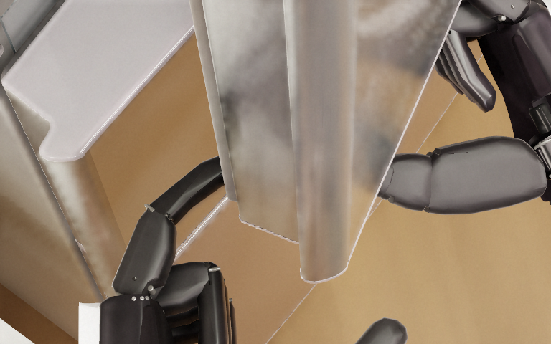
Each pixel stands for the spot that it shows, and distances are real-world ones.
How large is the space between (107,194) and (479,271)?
3.206 ft

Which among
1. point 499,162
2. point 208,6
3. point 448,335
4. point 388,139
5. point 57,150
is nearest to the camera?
point 208,6

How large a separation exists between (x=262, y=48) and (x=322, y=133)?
0.157 feet

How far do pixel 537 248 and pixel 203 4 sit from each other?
1408 millimetres

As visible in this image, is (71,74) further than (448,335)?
No

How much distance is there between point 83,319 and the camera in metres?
1.042

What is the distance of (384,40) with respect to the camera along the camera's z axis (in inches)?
33.16

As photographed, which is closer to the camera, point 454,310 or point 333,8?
point 333,8

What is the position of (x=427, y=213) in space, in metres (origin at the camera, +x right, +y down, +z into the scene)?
(0.154, 0.042, 2.161)

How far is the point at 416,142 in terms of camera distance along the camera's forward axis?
6.814 ft

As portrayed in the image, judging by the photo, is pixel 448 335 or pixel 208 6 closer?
pixel 208 6

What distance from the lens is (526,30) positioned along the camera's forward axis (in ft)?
3.941

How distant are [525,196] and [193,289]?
23.9 cm

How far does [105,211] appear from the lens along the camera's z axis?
1238 mm

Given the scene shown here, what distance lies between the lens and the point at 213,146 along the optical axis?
4.438ft

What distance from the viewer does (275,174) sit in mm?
975

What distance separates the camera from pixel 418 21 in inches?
37.24

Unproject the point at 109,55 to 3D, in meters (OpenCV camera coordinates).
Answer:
(-0.088, -0.062, 1.136)

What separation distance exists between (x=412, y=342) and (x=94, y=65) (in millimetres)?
1043

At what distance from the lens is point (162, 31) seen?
113.9 centimetres

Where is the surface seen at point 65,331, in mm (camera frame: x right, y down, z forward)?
(-205, 156, 2089)

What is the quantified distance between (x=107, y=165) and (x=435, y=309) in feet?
3.271

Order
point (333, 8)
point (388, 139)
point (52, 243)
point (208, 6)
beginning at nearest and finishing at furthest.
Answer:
point (333, 8), point (208, 6), point (388, 139), point (52, 243)
